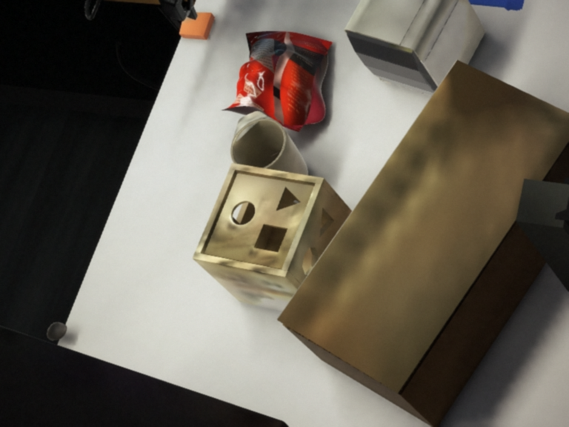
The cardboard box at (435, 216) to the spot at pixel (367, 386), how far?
24 cm
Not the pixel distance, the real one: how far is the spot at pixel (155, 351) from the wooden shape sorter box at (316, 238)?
31 cm
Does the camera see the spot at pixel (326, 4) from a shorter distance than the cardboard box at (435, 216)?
nope
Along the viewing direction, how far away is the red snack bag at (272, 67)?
238 cm
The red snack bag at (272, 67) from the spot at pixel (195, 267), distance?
30 cm
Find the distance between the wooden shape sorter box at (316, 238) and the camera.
219 cm
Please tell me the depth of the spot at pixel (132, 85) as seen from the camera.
331 cm
